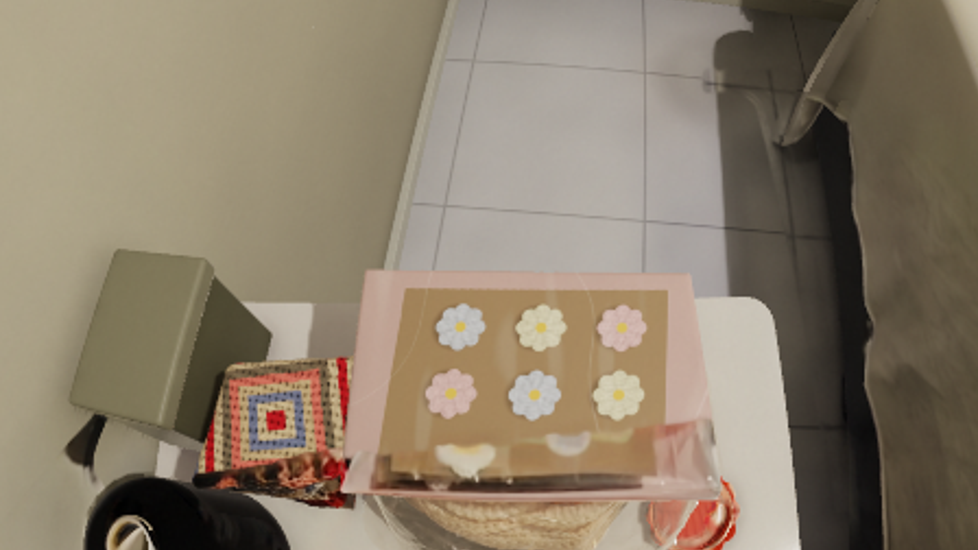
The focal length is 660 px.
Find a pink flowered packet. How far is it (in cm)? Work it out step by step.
Position in the image: (555, 402)
Endpoints: (349, 386), (707, 386)
Size in pixels = 707 − 349 = 358 px
Real size ≈ 25.4 cm
Depth = focal length × real size ÷ size in pixels = 660 × 25.4 ÷ 358 = 46.8 cm
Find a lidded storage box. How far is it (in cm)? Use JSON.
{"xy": [134, 302], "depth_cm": 44.7}
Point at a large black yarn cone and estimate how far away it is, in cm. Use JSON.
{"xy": [164, 531], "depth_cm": 37.0}
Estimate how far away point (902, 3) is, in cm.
97.4
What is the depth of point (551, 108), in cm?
166.6
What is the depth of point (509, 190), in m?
1.551
